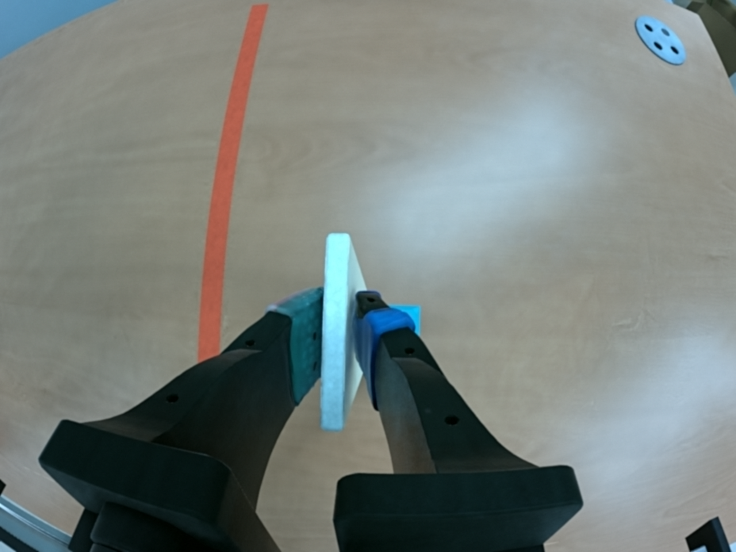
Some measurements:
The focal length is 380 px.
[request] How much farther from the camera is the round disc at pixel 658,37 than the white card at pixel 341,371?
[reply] Approximately 8.3 in.
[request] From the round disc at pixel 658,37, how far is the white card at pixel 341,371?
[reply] Approximately 20.6 in.
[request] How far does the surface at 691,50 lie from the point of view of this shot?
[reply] Approximately 11.8 in.
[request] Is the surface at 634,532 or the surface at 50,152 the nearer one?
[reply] The surface at 634,532.
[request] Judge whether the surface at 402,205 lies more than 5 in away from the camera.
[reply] Yes.
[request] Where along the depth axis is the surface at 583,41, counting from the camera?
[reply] Approximately 12.1 in.
